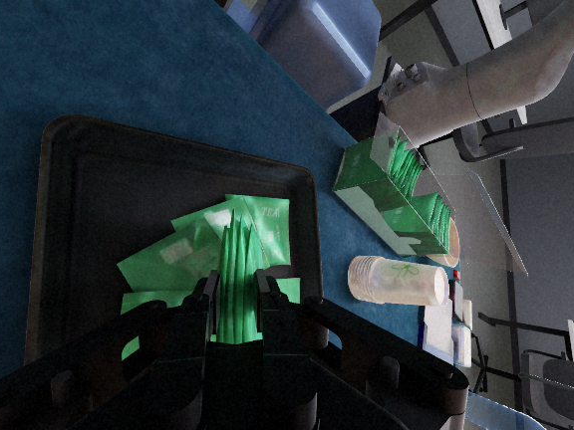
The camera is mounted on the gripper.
Question: the surface at (227, 374) or the surface at (72, 255) nearer to camera
Answer: the surface at (227, 374)

Question: Can you tell how far the black tray at (88, 163) is from the camera?
Answer: 7.0 inches

Question: how much further is the box at (451, 218) than the surface at (249, 86) from the cam
Answer: 1.9 inches

Question: Work out how far the green tea sachet at (169, 259) is from the camera's viewpoint.
Answer: 8.1 inches

Question: Guess how far the surface at (371, 299) is from the lens.
Answer: 15.3 inches

Question: What depth does the camera see the surface at (36, 336) at?
Answer: 4.9 inches

Question: Could you tell me how far apart the surface at (402, 93) and the surface at (36, 336) really are?
Answer: 26.0 inches

